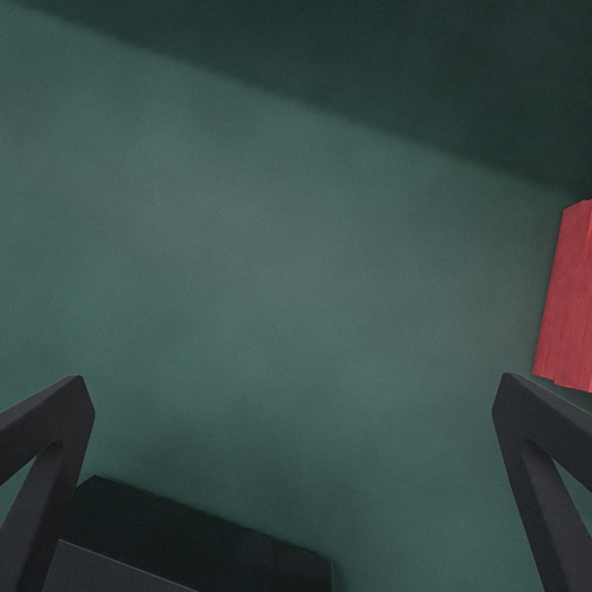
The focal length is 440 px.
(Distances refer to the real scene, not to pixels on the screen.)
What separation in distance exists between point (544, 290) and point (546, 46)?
490 millimetres

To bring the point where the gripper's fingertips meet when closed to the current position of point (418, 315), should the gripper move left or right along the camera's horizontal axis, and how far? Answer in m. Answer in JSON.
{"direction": "right", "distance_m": 0.245}

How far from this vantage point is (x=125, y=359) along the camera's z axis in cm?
91.5

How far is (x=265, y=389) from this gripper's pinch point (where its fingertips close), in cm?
80.6

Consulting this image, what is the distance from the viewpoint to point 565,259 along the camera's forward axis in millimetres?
828

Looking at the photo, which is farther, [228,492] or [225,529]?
[228,492]

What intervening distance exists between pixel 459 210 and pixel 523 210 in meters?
0.123

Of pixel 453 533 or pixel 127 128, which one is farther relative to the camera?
pixel 127 128

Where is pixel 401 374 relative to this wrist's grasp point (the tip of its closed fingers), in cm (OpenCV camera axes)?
(21.1, 13.1, 77.2)

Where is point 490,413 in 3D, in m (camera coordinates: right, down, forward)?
(0.380, 0.230, 0.868)

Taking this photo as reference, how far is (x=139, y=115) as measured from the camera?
0.936m

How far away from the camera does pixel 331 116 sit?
2.990 feet

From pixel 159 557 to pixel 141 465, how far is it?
25.0 cm

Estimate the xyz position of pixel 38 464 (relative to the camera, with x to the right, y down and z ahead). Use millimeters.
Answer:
(-55, 36, 96)

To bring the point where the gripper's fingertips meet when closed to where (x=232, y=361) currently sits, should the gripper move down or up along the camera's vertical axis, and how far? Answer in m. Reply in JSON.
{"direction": "down", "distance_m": 0.109}

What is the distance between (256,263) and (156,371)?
30.2 centimetres

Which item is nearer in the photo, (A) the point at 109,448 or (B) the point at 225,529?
(B) the point at 225,529

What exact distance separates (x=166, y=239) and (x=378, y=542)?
29.11 inches

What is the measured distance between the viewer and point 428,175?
89.4 centimetres

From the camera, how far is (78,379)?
10.3 cm

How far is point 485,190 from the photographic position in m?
0.886

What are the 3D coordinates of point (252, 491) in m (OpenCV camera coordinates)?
(-0.087, 0.391, 0.888)

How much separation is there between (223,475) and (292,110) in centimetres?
75.6

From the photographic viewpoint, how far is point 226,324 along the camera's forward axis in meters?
0.906

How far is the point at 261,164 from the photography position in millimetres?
915
